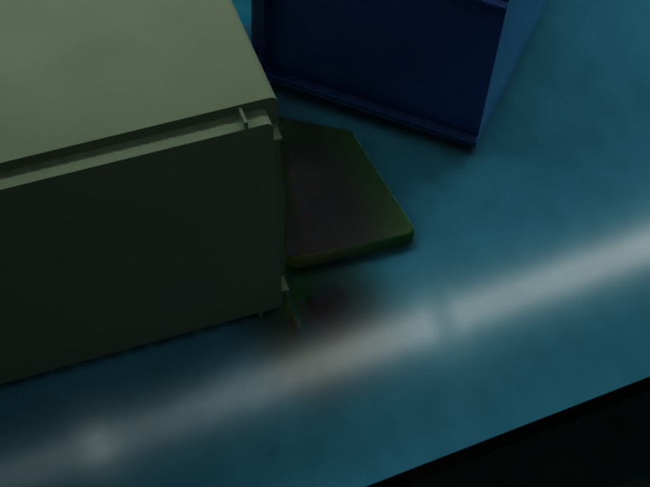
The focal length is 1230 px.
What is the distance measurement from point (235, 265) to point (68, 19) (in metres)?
0.288

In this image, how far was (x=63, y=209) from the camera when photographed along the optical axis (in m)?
1.099

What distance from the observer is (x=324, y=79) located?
148.1cm

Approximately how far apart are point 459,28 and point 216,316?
40.5 cm

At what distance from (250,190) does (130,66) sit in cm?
15.9

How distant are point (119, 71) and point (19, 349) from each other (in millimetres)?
304

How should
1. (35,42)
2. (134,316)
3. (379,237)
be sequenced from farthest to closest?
(379,237), (134,316), (35,42)

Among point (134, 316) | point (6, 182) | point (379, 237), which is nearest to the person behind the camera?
point (6, 182)

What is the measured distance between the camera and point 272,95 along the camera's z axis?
111.0cm

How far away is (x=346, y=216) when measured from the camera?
4.536 ft

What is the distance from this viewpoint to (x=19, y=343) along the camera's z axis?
122.2cm

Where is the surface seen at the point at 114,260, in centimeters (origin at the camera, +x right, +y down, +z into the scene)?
(-20.0, 1.6, 117.5)

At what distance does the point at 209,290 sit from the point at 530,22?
561 mm

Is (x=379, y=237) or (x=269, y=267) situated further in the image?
(x=379, y=237)

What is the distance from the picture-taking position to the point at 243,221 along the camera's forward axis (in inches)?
46.97

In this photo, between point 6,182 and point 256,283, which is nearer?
point 6,182

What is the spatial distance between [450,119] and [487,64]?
107 mm

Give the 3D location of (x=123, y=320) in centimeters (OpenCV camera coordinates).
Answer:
(-20.3, 7.7, 124.8)

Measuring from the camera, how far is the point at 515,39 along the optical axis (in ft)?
4.768

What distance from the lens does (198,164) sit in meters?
1.113

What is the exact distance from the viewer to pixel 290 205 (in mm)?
1393

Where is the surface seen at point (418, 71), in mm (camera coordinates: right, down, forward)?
(107, -196, 1407)
